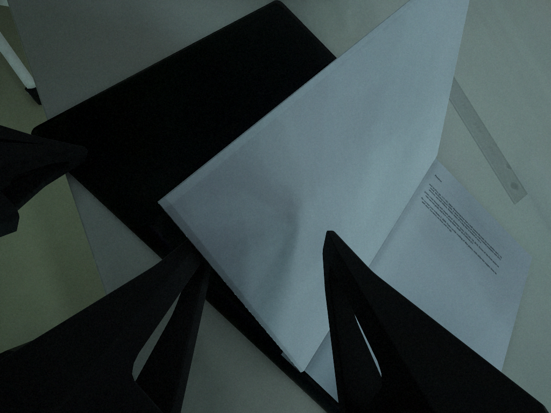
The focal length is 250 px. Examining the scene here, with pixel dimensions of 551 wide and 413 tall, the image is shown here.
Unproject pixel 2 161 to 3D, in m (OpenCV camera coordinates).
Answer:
(-0.145, -0.024, 0.136)

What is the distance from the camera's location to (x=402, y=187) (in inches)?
9.74

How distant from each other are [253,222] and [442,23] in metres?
0.21

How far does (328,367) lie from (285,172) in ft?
0.62

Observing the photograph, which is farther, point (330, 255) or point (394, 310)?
point (330, 255)

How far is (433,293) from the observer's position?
0.27 metres

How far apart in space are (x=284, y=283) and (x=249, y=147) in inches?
3.04

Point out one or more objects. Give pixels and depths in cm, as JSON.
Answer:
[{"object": "clear ruler", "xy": [479, 127], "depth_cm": 40.7}]

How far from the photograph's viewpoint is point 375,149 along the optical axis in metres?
0.17

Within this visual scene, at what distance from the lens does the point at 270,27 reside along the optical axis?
320mm

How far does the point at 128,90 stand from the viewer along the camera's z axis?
23.8 centimetres

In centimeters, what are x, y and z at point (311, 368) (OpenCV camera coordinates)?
(3.0, 13.3, 20.9)

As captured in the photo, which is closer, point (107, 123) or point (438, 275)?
point (107, 123)

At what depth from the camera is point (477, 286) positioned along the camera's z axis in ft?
0.96

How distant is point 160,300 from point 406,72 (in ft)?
0.61

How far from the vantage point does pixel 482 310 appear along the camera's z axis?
11.29 inches

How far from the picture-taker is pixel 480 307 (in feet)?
0.94

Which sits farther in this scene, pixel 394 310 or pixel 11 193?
pixel 11 193
